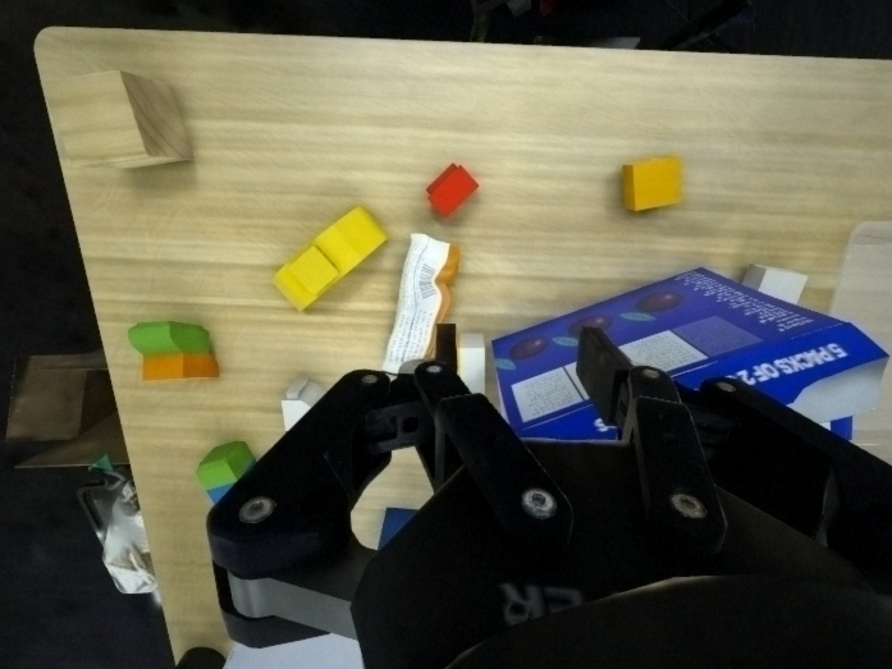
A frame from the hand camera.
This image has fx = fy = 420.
the snack bar @ [433, 305] lateral side relative to the gripper	left
the red brick @ [460, 181] lateral side relative to the gripper	left
the spot at pixel [806, 207] lateral side relative to the gripper	right
the plain wooden cube @ [138, 119] lateral side relative to the gripper	left
